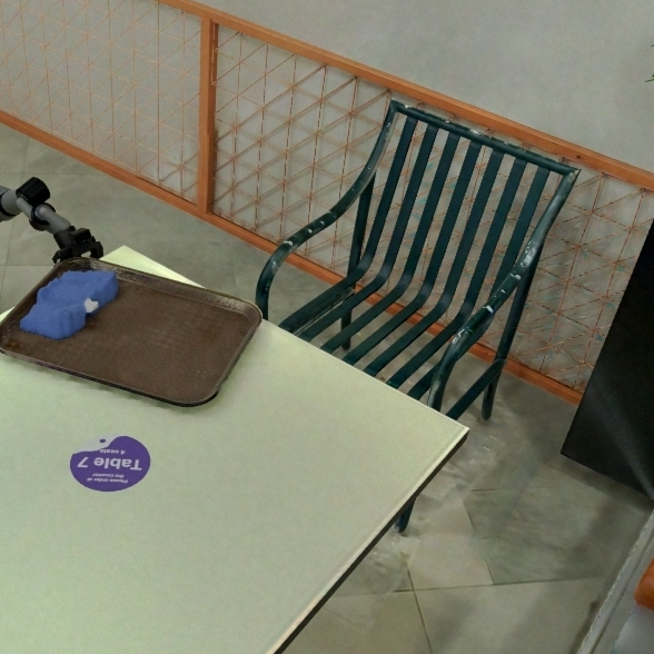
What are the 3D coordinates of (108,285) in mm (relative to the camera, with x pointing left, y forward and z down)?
(407, 1762, -78)

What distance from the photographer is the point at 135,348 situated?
1669 millimetres

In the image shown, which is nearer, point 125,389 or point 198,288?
point 125,389

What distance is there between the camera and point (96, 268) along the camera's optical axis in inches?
72.12

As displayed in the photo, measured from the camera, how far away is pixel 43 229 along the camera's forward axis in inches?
89.91

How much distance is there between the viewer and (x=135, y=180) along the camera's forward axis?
3514mm

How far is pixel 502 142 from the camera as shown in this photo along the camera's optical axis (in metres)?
2.330

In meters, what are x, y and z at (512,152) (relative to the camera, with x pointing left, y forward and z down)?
(-0.448, 2.319, -0.421)

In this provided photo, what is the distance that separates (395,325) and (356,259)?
1.037ft

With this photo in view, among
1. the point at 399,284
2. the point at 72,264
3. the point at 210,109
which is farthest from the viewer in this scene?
the point at 210,109

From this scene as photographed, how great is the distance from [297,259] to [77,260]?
56.95 inches

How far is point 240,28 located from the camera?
291.1 cm

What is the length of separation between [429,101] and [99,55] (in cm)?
131.9

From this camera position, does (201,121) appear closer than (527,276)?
No

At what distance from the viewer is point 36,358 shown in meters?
1.619

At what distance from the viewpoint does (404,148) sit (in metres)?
2.460

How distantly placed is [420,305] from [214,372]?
3.155 feet
